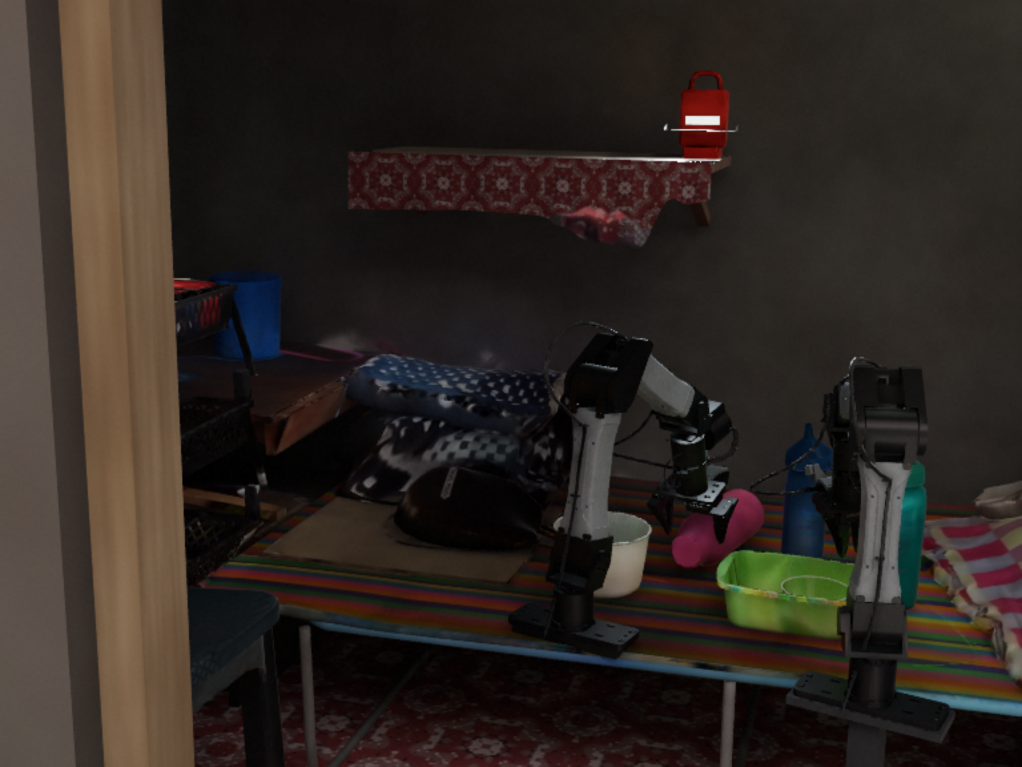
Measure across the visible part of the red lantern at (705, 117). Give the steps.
True size ≈ 14.8 cm
Edge pixels: (682, 156), (723, 89)
Size in pixels = √((723 - 682)² + (156 - 89)²) = 79 px
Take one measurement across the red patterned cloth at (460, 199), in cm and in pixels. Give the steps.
True size ≈ 63.0 cm
Edge pixels: (348, 196), (662, 205)
Size in pixels = √((662 - 348)² + (205 - 196)²) = 314 px
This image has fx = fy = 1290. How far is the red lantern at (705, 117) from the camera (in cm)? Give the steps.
Distance from the camera = focal length × true size / size in pixels = 1290 × 14.8 / 79 = 241.7 cm
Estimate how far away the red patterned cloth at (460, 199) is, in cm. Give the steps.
Distance from the camera = focal length × true size / size in pixels = 1290 × 63.0 / 314 = 258.8 cm
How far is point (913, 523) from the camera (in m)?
2.078
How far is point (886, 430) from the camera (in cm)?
168.0
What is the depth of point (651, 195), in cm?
241.7
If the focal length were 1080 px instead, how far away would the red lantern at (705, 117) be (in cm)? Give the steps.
Distance from the camera = focal length × true size / size in pixels = 1080 × 14.8 / 79 = 202.3 cm
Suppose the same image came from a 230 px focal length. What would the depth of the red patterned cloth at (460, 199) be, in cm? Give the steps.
Distance from the camera = focal length × true size / size in pixels = 230 × 63.0 / 314 = 46.1 cm
